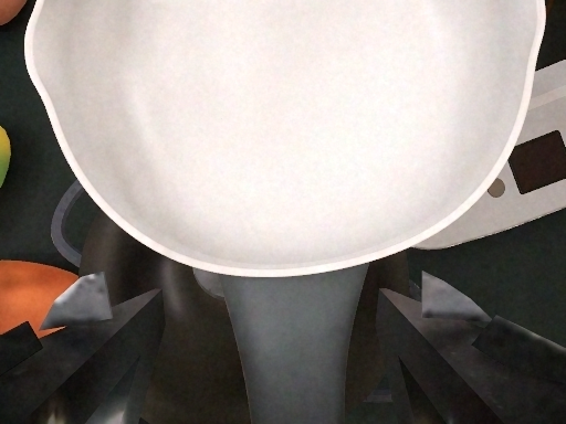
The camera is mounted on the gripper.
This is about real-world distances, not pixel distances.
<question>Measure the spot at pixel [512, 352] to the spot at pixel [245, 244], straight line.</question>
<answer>8.1cm</answer>
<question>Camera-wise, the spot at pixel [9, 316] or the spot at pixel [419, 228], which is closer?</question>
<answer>the spot at pixel [419, 228]</answer>
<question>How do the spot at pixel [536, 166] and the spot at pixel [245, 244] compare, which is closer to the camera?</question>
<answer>the spot at pixel [245, 244]</answer>
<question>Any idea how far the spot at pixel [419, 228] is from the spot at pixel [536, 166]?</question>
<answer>14.0cm</answer>
